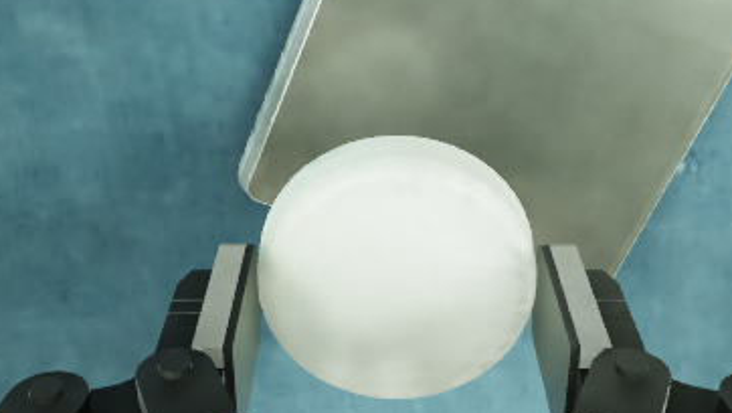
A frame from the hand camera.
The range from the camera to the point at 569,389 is 17.2 cm.
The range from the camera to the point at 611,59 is 25.3 cm.
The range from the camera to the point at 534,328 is 20.5 cm.
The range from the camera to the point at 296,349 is 20.8 cm.
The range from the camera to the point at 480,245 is 19.7 cm.
